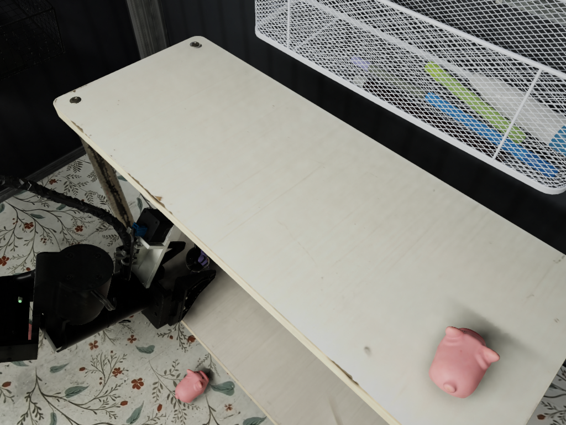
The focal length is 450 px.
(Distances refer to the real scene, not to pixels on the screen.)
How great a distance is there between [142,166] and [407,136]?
40.7 centimetres

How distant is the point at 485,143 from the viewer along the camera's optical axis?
0.420 metres

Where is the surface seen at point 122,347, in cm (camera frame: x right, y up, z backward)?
(-23.4, -19.8, -66.1)

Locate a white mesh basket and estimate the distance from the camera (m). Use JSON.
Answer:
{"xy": [462, 145], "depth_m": 0.430}

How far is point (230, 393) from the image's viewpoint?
2.043ft

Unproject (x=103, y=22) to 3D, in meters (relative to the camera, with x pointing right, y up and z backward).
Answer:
(-0.351, 0.371, -0.884)

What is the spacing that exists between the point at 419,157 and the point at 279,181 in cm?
34.4

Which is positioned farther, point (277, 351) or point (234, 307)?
point (234, 307)

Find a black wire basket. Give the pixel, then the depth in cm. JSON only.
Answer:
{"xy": [25, 68], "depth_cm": 65.9}

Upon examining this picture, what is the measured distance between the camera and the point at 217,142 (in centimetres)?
43.4

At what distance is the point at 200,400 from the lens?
0.616 m

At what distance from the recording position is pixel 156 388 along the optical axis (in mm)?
626

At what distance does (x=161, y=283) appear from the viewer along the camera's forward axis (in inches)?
25.83

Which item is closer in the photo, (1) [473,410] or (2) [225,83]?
(1) [473,410]

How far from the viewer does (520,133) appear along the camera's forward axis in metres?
0.422

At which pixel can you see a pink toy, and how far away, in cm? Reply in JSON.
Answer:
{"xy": [467, 348], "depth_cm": 27.9}

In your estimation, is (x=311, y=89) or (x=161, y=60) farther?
(x=311, y=89)

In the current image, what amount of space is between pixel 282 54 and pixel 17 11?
45.0 centimetres

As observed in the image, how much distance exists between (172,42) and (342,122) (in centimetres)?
64.7

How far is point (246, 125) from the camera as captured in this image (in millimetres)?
451
